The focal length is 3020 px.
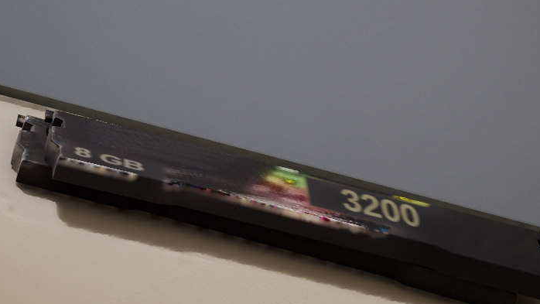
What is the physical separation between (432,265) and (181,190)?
0.065 meters

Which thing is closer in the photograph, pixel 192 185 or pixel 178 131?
pixel 192 185

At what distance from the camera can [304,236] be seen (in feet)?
2.430

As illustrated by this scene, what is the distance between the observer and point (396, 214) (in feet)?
2.477

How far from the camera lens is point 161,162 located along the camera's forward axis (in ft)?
2.430

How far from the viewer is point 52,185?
2.416 feet

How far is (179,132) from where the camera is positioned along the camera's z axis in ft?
2.591

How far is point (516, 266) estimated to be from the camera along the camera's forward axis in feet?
2.452

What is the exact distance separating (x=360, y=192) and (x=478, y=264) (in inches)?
1.48

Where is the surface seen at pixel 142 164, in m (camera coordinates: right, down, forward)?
(-0.031, 0.003, 0.736)

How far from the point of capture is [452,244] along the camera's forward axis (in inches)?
29.44

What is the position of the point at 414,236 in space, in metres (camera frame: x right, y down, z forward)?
(0.036, 0.021, 0.746)

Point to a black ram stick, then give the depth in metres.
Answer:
(153, 165), 0.737 metres

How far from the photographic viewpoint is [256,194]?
29.14 inches

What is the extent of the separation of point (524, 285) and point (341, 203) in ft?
0.163
